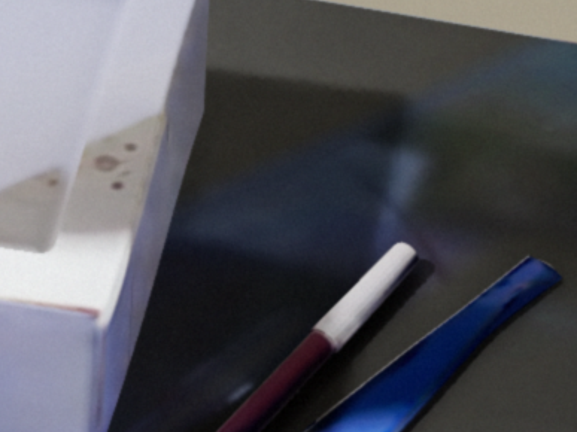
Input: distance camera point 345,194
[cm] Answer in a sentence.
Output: The z-distance from the camera to point 345,194 is 106.5 centimetres.
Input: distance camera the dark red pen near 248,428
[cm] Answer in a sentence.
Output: The z-distance from the camera to the dark red pen near 248,428 is 97.8 centimetres.
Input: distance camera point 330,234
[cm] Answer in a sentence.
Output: The z-distance from the camera to point 330,234 is 105.2 centimetres.
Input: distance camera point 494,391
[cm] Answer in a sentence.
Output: The z-distance from the camera to point 494,391 is 99.9 centimetres.
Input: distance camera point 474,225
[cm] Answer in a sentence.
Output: The z-distance from the camera to point 474,225 is 105.2 centimetres.
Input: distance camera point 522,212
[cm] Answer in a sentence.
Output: The z-distance from the camera to point 522,212 is 105.6 centimetres.
